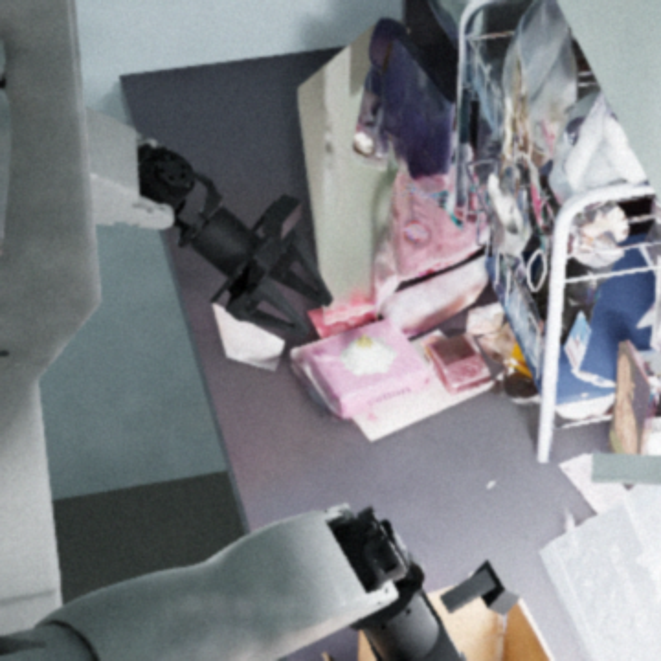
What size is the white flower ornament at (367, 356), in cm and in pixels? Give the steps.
True span: about 4.9 cm
Edges: (352, 341), (383, 372)
Span in pixels = sqrt((383 - 352)^2 + (372 - 341)^2) = 44 px
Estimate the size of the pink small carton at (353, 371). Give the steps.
True span: about 12.9 cm
Edges: (306, 388), (416, 351)
Span in pixels = sqrt((416 - 306)^2 + (388 - 351)^2) = 116 px
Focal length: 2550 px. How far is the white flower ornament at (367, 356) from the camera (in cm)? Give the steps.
Distance = focal length * true span / span in pixels = 2550 * 4.9 / 44 = 284.0 cm
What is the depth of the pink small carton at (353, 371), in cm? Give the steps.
Distance = focal length * true span / span in pixels = 2550 * 12.9 / 116 = 283.6 cm
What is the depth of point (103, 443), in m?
3.647
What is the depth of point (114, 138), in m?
2.662
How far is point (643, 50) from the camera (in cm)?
227.9
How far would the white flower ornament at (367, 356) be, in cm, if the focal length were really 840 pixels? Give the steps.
Distance = focal length * true span / span in pixels = 840 * 4.9 / 44 = 93.5 cm
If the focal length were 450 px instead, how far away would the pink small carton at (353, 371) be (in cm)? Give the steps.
Distance = focal length * true span / span in pixels = 450 * 12.9 / 116 = 50.0 cm
